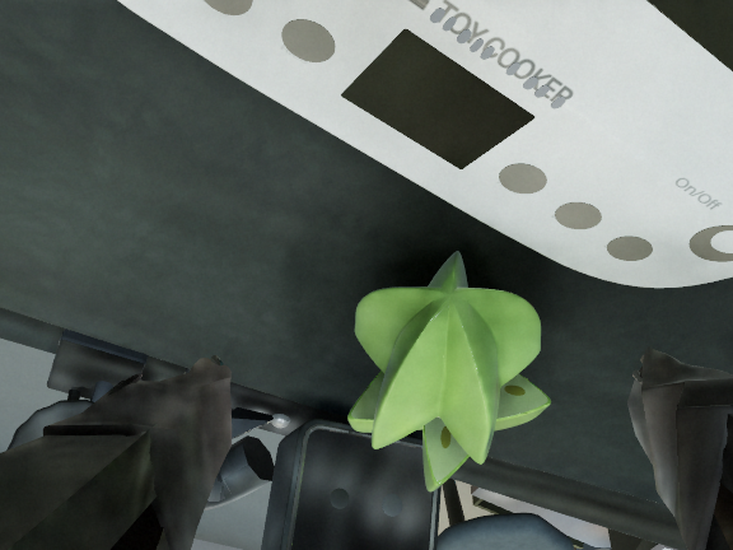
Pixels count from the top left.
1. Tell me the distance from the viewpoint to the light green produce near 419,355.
6.2 inches
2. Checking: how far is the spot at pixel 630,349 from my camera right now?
8.6 inches
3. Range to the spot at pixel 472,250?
7.6 inches
